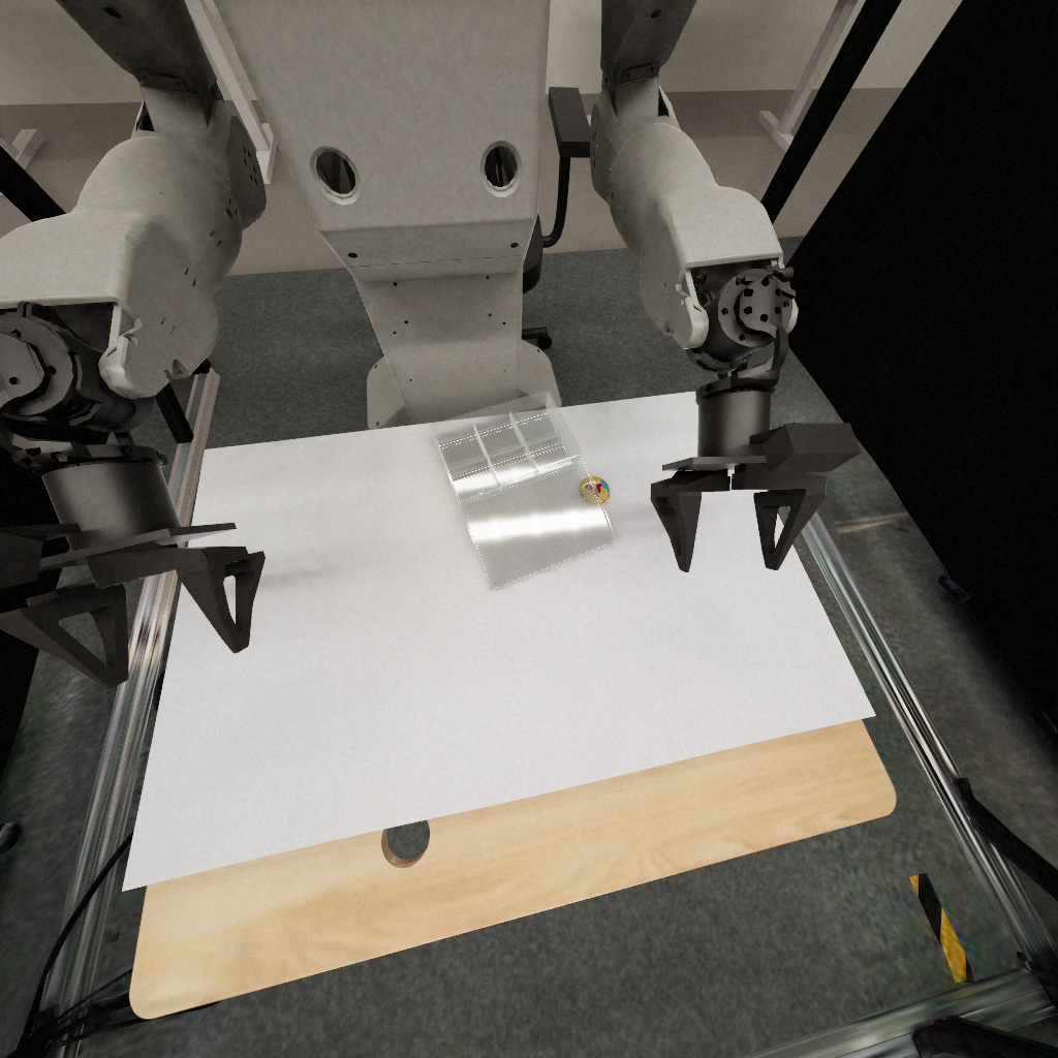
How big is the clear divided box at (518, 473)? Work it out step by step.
Actual size ≈ 25.2 cm
Edges: (493, 405), (555, 569)
Size in pixels = √((555 - 493)² + (569 - 405)²) = 175 px
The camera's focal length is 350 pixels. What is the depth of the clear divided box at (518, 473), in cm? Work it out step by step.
Depth = focal length · actual size / size in pixels = 350 · 25.2 / 175 = 50.4 cm
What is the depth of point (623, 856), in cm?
36.9
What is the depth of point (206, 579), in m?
0.246
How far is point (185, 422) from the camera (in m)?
1.161
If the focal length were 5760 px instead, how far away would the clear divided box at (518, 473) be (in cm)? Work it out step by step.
Depth = focal length · actual size / size in pixels = 5760 · 25.2 / 175 = 829.4 cm
